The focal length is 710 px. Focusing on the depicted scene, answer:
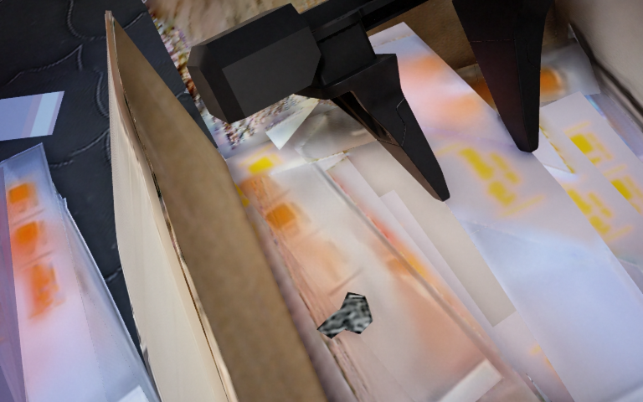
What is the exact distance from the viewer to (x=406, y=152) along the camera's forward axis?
0.28m

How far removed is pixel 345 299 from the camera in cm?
40.7

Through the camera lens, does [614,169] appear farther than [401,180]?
No

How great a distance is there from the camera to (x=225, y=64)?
0.24 m

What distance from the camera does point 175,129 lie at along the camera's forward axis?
1.242 ft

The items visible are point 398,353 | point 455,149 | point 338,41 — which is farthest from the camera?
point 398,353

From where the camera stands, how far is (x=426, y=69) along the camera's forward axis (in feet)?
1.19

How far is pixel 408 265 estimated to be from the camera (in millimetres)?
417

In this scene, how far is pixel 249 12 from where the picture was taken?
1.351 ft

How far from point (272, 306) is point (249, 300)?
0.06 metres

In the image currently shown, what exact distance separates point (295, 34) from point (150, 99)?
0.464 feet

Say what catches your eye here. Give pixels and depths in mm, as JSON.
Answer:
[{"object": "plastic sleeve", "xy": [27, 180], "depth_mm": 527}, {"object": "small crumpled scrap", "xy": [357, 322], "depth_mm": 396}, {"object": "plastic strip", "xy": [30, 124], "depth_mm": 566}]

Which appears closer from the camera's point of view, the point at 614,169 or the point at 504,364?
the point at 504,364

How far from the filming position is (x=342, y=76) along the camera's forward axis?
0.26 meters

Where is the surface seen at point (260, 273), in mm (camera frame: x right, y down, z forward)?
(-34, 40, 391)

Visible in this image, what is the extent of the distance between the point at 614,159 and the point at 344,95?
8.60 inches

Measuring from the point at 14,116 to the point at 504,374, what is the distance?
431 millimetres

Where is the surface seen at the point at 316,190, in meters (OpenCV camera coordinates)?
(-0.004, -0.007, 0.459)
